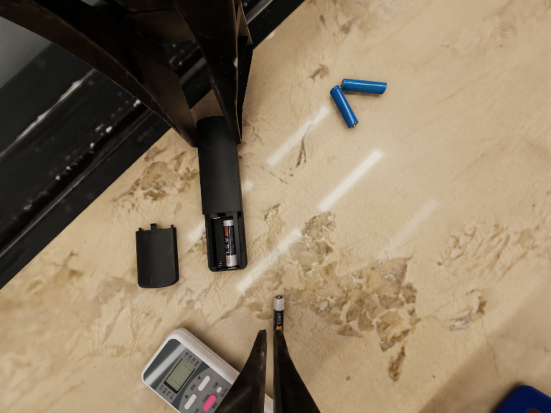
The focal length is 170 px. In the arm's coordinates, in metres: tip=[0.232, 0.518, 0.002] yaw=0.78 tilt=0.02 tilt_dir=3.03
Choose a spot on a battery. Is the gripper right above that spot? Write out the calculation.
Battery: pixel (276, 307)
Spot straight below the gripper: (273, 309)
Gap right in the image ~ 0.003 m
Gap up in the image ~ 0.008 m
Image right, in the arm's axes = (cos(yaw), sin(yaw)) = (cos(0.78), sin(0.78)) = (0.711, 0.703)
Image up, in the arm's axes = (-sin(yaw), cos(yaw)) = (-0.703, 0.711)
Move = gap right * image right + gap up * image up = 0.003 * (0.711, 0.703) + 0.008 * (-0.703, 0.711) = (-0.003, 0.008) m
New position = tip + move = (0.232, 0.518) + (-0.003, 0.008) = (0.229, 0.526) m
Distance to move = sqrt((-0.003)**2 + 0.008**2) = 0.009 m
Lined up (within 0.02 m)? 0.009 < 0.02, so yes
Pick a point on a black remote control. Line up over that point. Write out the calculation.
Black remote control: pixel (214, 152)
Spot straight below the gripper: (273, 309)
Gap right in the image ~ -0.057 m
Gap up in the image ~ 0.153 m
Image right, in the arm's axes = (cos(yaw), sin(yaw)) = (cos(0.78), sin(0.78)) = (0.711, 0.703)
Image up, in the arm's axes = (-sin(yaw), cos(yaw)) = (-0.703, 0.711)
Move = gap right * image right + gap up * image up = -0.057 * (0.711, 0.703) + 0.153 * (-0.703, 0.711) = (-0.148, 0.069) m
New position = tip + move = (0.232, 0.518) + (-0.148, 0.069) = (0.084, 0.587) m
Distance to move = sqrt((-0.148)**2 + 0.069**2) = 0.163 m
Lined up to begin with (within 0.02 m)? 0.163 >= 0.02, so no
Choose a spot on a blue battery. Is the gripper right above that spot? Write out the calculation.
Blue battery: pixel (358, 87)
Spot straight below the gripper: (273, 309)
Gap right in the image ~ 0.084 m
Gap up in the image ~ 0.223 m
Image right, in the arm's axes = (cos(yaw), sin(yaw)) = (cos(0.78), sin(0.78)) = (0.711, 0.703)
Image up, in the arm's axes = (-sin(yaw), cos(yaw)) = (-0.703, 0.711)
Move = gap right * image right + gap up * image up = 0.084 * (0.711, 0.703) + 0.223 * (-0.703, 0.711) = (-0.097, 0.218) m
New position = tip + move = (0.232, 0.518) + (-0.097, 0.218) = (0.135, 0.736) m
Distance to move = sqrt((-0.097)**2 + 0.218**2) = 0.239 m
Lined up (within 0.02 m)? 0.239 >= 0.02, so no
